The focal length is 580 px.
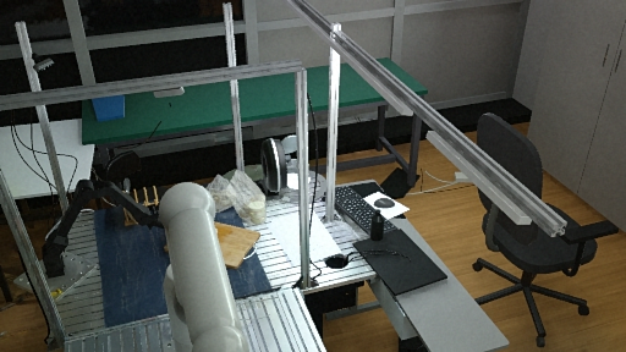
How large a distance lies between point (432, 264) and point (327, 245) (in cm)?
43.2

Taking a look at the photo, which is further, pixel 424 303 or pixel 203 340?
pixel 424 303

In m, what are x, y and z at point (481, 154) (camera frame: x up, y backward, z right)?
(0.050, -1.353, 0.389)

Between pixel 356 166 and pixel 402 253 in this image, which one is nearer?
pixel 402 253

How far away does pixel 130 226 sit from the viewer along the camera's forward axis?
8.344 ft

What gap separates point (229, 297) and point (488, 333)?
4.099ft

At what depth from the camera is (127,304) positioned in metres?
2.140

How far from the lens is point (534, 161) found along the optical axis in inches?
93.00

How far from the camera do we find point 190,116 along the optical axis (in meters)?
3.450

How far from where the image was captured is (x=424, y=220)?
379.8cm

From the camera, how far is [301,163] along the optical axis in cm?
189.6

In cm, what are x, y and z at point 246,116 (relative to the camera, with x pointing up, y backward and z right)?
(35.0, -344.5, -39.3)

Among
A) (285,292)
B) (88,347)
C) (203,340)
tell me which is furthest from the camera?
(285,292)

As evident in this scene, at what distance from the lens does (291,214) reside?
2.601 metres

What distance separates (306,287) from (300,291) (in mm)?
83

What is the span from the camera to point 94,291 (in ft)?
7.232

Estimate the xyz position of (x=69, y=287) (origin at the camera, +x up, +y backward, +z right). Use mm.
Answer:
(-421, -2196, -917)

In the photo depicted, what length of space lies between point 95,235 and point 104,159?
0.893 meters

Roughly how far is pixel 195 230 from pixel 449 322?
1.217 meters

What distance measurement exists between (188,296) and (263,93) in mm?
2736

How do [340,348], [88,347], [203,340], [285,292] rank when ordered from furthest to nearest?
[340,348]
[285,292]
[88,347]
[203,340]

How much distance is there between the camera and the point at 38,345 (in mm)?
2934

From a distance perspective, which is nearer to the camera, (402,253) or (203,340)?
(203,340)
